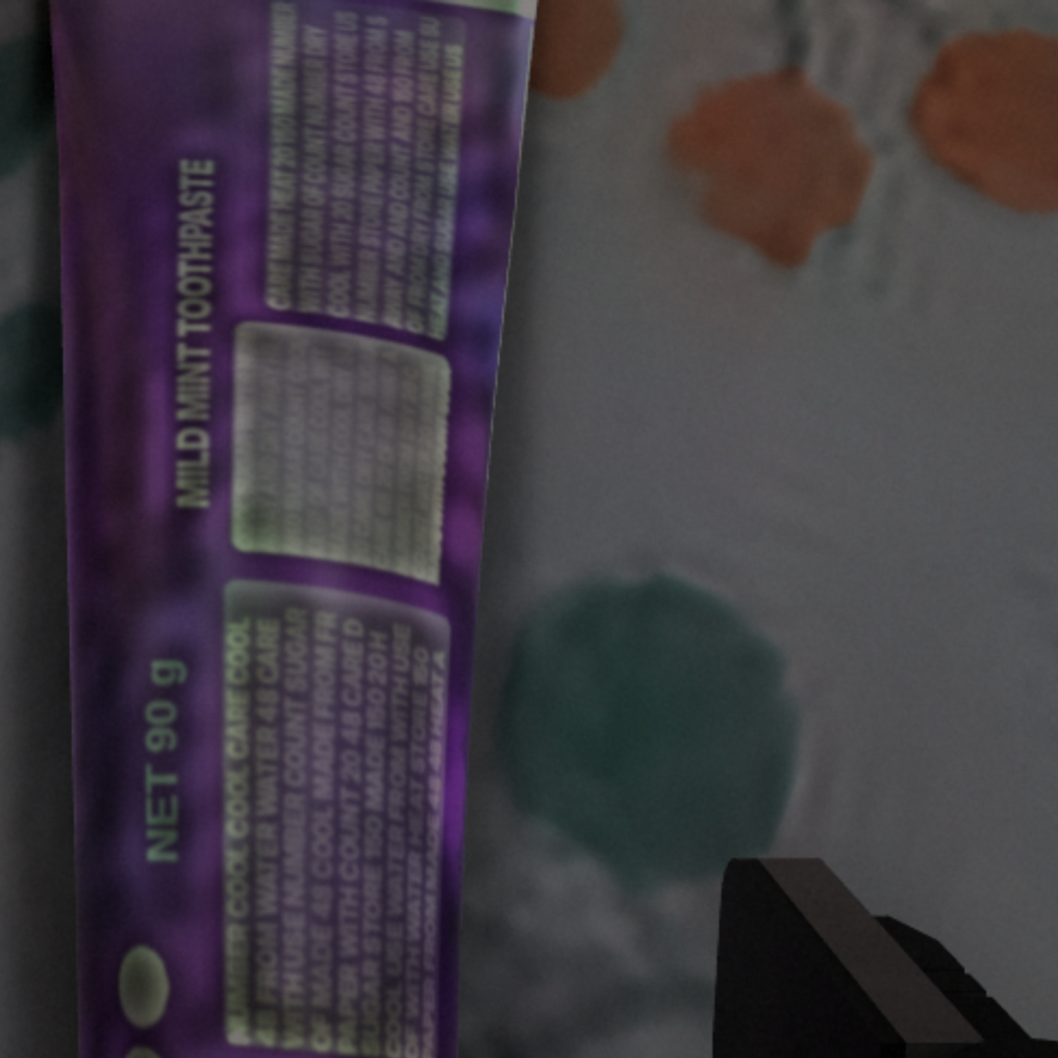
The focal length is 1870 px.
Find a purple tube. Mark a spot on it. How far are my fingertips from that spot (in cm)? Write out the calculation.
Where the fingertips would meet: at (283, 965), depth ≈ 15.5 cm
Purple tube: at (303, 1026), depth ≈ 14.8 cm
Ahead = object depth - fingertip depth = 14.8 - 15.5 = -0.7 cm
Right of the fingertips ≈ 0.1 cm
Down from the fingertips ≈ 0.4 cm
Total distance = sqrt(ahead^2 + right^2 + down^2) = sqrt((-0.7)^2 + 0.1^2 + 0.4^2) = 0.8 cm
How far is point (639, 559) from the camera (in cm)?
18.8
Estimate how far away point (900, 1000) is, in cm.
12.2
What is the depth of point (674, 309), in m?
0.19
